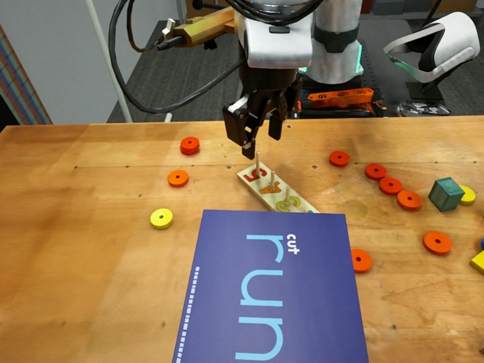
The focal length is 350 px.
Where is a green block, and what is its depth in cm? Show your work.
Pixel: (439, 194)
Edge pixels: (434, 183), (457, 206)
Size in pixels = √((457 − 434)² + (206 − 183)²) = 33 px
Real size ≈ 5.1 cm
Distance from the camera = focal length × real size / size in pixels = 350 × 5.1 / 33 = 54.1 cm
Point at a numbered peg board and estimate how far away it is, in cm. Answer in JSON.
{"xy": [268, 180], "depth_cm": 60.9}
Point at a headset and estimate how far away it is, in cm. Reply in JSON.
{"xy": [436, 37], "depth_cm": 89.0}
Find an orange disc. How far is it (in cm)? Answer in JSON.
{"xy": [440, 239], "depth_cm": 50.9}
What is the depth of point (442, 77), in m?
0.91
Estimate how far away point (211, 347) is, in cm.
31.1
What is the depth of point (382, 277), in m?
0.48
